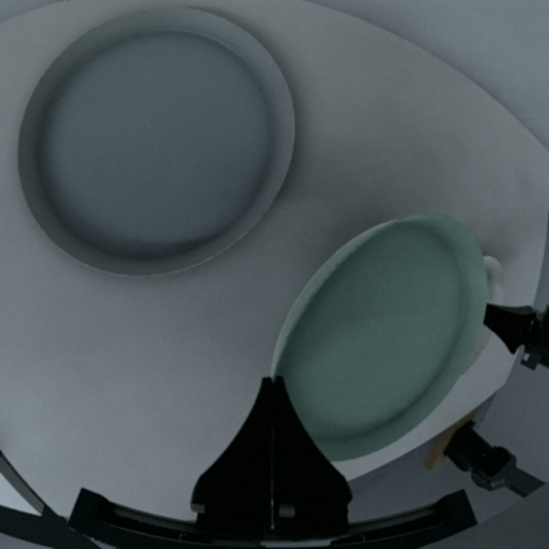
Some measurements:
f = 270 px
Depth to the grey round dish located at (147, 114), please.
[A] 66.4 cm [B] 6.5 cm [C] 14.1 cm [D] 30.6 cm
C

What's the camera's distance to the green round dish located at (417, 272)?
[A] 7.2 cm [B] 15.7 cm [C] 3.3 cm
B

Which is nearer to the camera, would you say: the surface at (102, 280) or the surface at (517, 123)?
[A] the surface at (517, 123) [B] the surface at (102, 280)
B

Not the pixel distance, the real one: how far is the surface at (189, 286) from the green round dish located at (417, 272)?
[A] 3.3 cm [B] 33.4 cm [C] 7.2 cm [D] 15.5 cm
D

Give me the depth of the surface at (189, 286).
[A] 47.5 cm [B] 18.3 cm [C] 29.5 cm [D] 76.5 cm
B

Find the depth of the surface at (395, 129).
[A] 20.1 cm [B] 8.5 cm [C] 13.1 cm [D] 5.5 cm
A

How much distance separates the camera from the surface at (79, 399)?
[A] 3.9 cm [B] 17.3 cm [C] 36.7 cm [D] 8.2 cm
B

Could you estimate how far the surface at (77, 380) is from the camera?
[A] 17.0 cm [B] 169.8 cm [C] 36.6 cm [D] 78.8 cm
A

